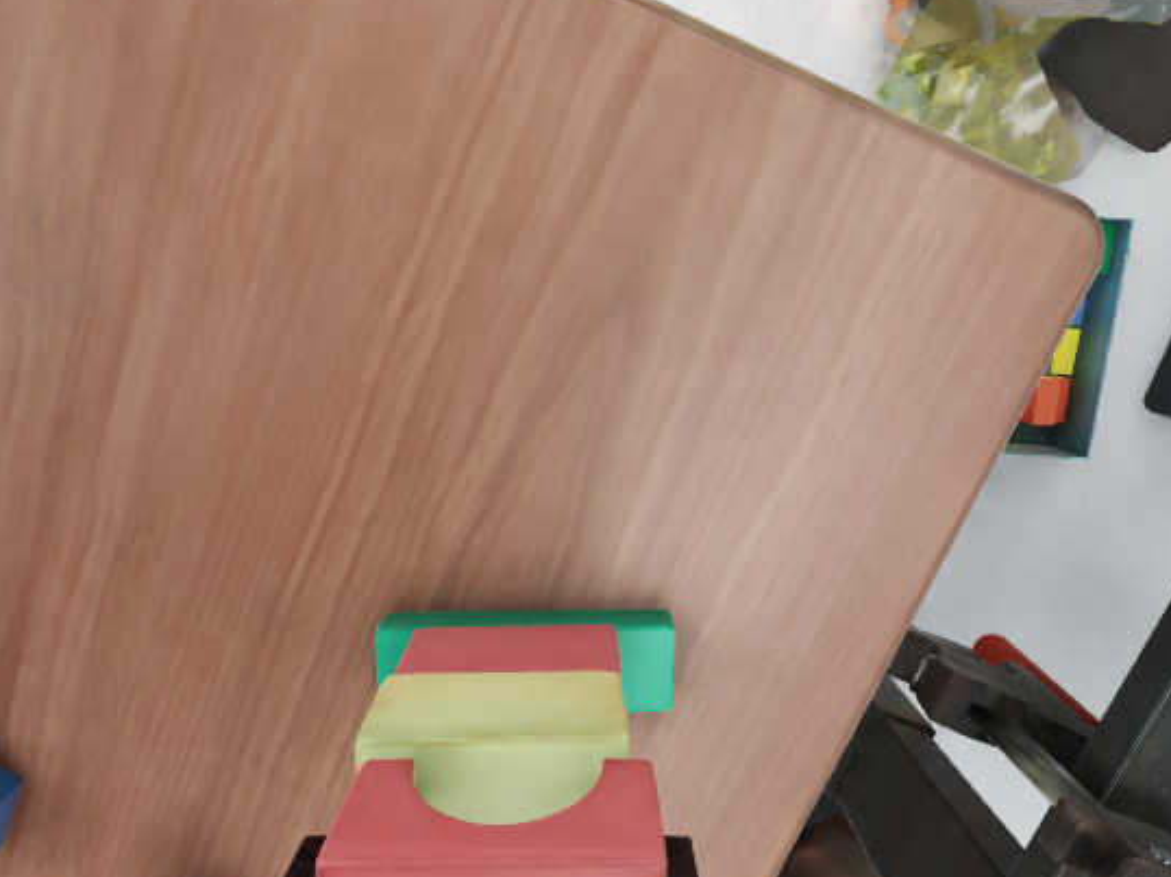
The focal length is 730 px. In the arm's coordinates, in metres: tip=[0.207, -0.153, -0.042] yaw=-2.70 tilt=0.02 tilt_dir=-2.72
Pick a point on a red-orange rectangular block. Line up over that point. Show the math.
Red-orange rectangular block: at (584, 643)
Where the gripper would land: (511, 798)
Offset right in the picture ≈ 0.017 m
Offset up in the picture ≈ 0.014 m
Picture right, in the arm's axes = (cos(yaw), sin(yaw)) = (cos(-2.70), sin(-2.70)) = (-0.904, -0.427)
Picture up, in the arm's axes = (-sin(yaw), cos(yaw)) = (0.427, -0.904)
Move = offset right · picture right + offset up · picture up = 0.017 · (-0.904, -0.427) + 0.014 · (0.427, -0.904) = (-0.009, -0.020) m
Target = tip + move = (0.207, -0.153) + (-0.009, -0.020) = (0.198, -0.173) m
Distance to move = √((-0.009)² + (-0.020)²) = 0.022 m
Lined up already (within 0.02 m)? 0.022 ≥ 0.02, so no
